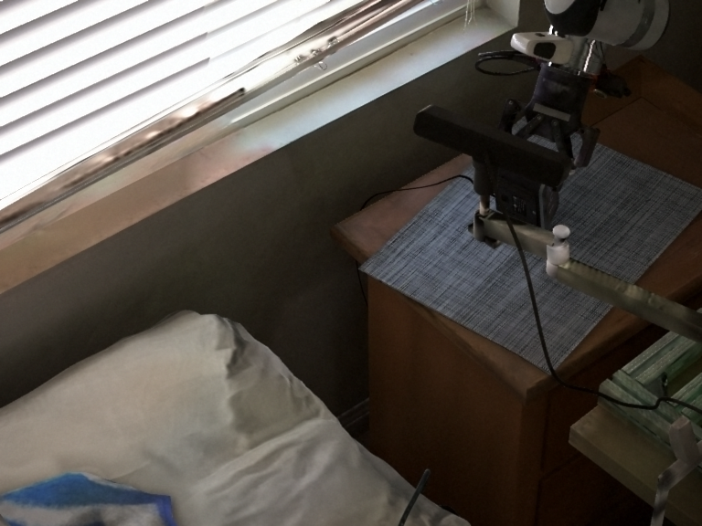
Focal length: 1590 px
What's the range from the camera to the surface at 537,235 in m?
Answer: around 1.71 m
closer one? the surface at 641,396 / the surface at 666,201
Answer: the surface at 641,396
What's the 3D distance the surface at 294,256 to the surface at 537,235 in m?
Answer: around 0.81 m
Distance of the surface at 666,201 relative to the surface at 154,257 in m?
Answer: around 0.76 m
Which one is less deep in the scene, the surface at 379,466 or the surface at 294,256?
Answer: the surface at 379,466
